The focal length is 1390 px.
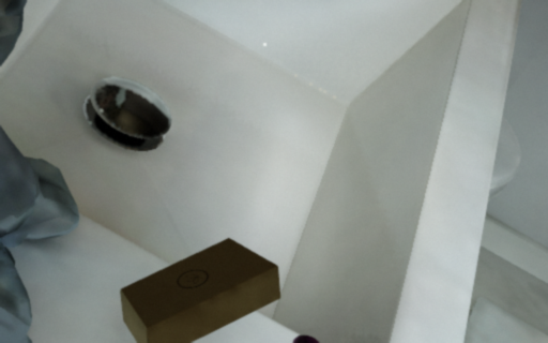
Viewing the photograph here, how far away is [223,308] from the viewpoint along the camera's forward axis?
738mm

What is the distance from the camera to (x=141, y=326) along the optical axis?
2.362ft

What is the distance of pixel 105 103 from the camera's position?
109.3 cm

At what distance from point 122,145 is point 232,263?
35.1 centimetres

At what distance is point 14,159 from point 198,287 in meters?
0.119

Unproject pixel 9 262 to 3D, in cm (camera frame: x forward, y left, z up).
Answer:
(70.3, 13.4, -4.6)

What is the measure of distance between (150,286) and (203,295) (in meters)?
0.033

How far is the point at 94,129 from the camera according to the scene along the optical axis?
1094 millimetres

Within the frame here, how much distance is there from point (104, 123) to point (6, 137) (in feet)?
1.277

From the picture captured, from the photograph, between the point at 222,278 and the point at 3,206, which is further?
the point at 222,278

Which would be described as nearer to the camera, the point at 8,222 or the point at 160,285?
the point at 8,222

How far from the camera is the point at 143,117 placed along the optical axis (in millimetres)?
1100

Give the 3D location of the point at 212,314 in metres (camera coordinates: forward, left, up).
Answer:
(0.735, 0.032, -0.075)

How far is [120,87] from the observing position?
43.87 inches

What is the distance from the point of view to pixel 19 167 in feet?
2.352

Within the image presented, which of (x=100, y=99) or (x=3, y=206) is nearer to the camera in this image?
(x=3, y=206)

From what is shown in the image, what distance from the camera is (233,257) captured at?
770 millimetres
